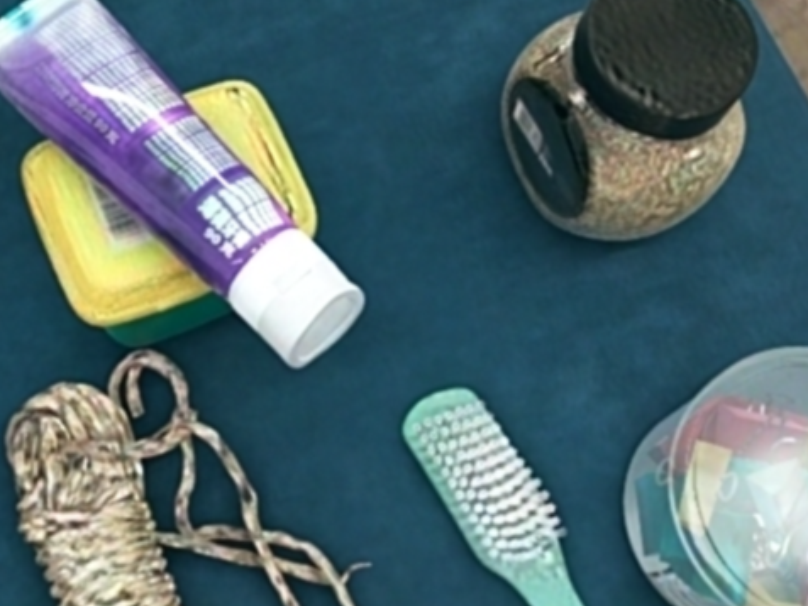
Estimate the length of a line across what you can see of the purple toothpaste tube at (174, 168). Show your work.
Real size ≈ 4.0 cm
Endpoints: (128, 213), (214, 130)
Apparent size = sqrt((214 - 128)^2 + (213 - 130)^2) = 120 px
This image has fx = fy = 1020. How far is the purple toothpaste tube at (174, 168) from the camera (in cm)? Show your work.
Depth = focal length * real size / apparent size = 1020 * 4.0 / 120 = 34.0 cm
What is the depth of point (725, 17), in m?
0.369
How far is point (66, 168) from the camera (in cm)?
35.3
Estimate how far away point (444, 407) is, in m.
0.414
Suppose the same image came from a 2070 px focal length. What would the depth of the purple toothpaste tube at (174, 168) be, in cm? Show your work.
Depth = focal length * real size / apparent size = 2070 * 4.0 / 120 = 69.0 cm
